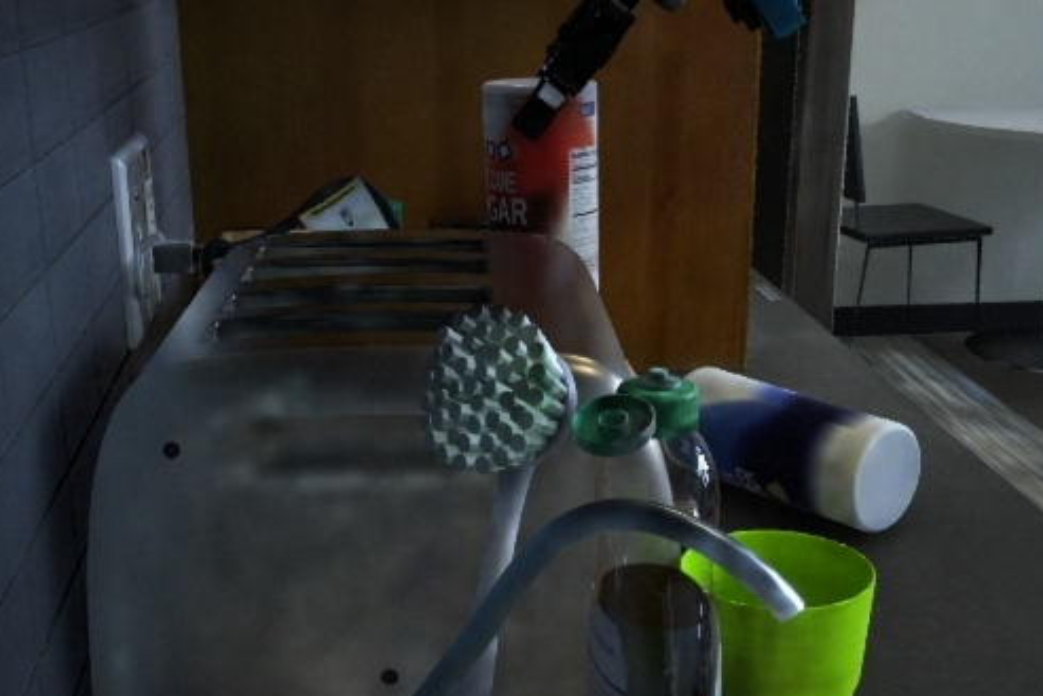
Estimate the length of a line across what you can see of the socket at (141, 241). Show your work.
Physical span ≈ 11.3 cm
Endpoints: (131, 137), (149, 323)
Apparent span = √((149 − 131)² + (323 − 137)²) = 187 px
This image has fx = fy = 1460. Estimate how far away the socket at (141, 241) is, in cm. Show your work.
Depth = focal length × physical span ÷ apparent span = 1460 × 11.3 ÷ 187 = 88.2 cm
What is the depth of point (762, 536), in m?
0.694
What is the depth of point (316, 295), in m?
0.745
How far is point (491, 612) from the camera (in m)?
0.411
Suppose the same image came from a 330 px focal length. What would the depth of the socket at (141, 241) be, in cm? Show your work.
Depth = focal length × physical span ÷ apparent span = 330 × 11.3 ÷ 187 = 19.9 cm
